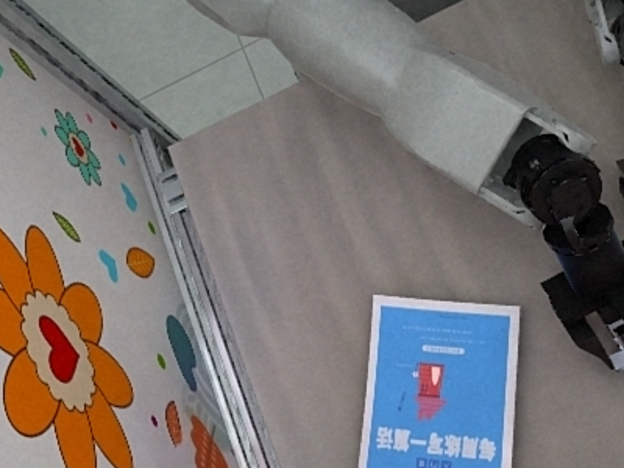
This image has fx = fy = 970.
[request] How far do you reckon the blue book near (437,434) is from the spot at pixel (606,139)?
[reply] 368 mm
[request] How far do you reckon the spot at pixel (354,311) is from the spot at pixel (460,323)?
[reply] 123 mm
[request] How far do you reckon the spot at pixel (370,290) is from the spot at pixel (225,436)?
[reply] 241 mm
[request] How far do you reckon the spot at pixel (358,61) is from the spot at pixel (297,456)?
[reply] 442 mm
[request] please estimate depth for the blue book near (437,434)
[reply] I'd say 1011 mm.
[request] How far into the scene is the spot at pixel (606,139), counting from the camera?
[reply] Approximately 1059 mm.
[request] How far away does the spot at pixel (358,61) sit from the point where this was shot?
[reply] Estimated at 889 mm.
